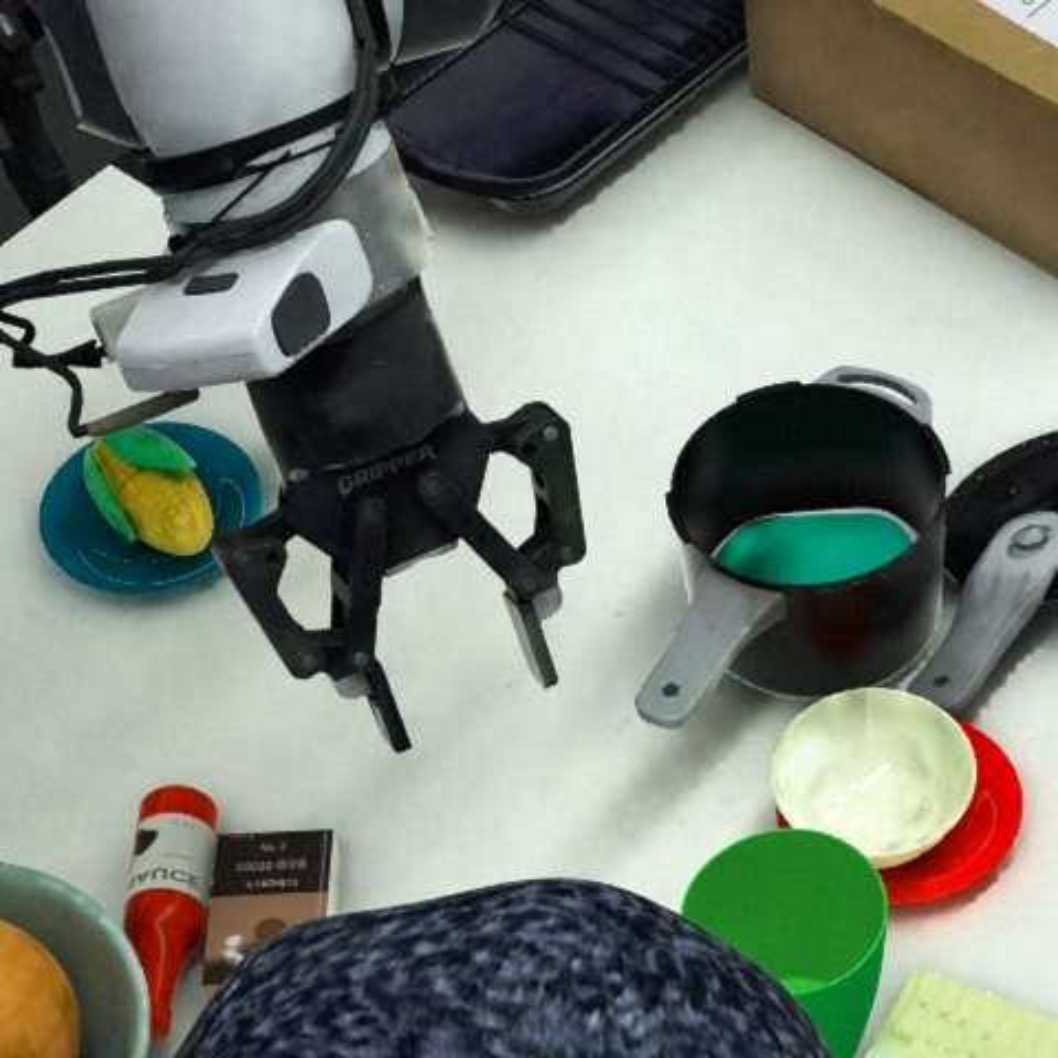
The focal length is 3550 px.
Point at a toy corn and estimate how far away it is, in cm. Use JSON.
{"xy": [175, 516], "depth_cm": 153.9}
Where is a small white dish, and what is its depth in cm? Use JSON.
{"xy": [887, 770], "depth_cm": 144.6}
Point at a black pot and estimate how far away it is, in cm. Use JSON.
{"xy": [770, 622], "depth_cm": 143.4}
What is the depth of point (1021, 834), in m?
1.436
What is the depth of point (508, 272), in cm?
168.4
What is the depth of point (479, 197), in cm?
172.1
